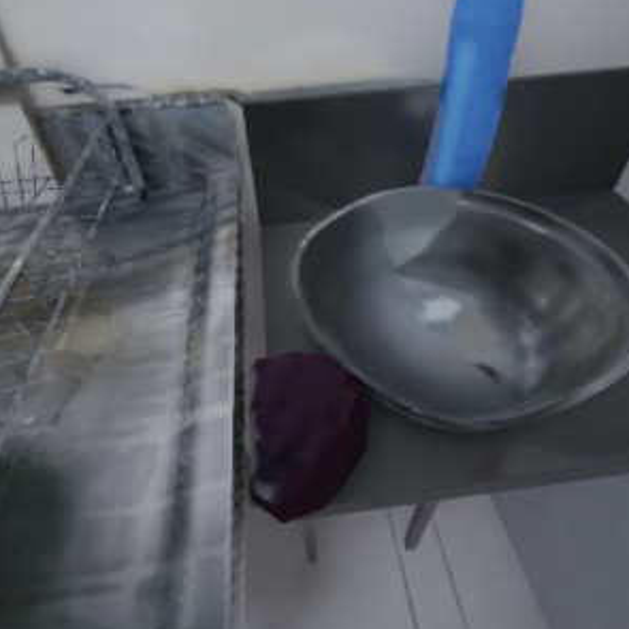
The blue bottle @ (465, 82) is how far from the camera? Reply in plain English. Looks like 377 mm.
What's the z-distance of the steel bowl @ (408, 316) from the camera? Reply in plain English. About 435 mm.
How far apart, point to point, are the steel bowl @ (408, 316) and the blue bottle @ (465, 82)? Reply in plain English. About 228 mm apart.
